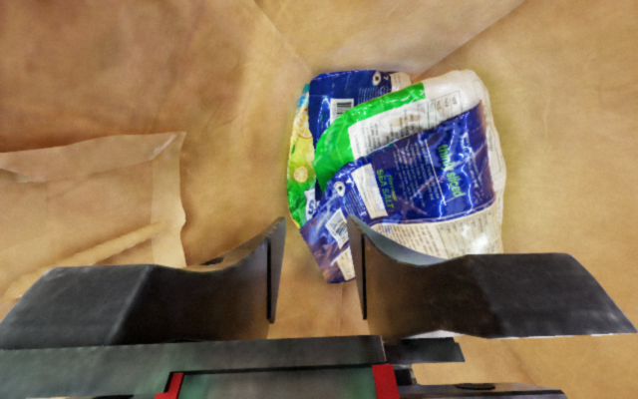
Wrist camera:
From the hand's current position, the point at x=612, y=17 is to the right.
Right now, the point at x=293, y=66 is 10 cm from the gripper tips.
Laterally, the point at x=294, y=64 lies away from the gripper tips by 1 cm left.
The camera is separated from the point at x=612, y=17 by 8 cm.
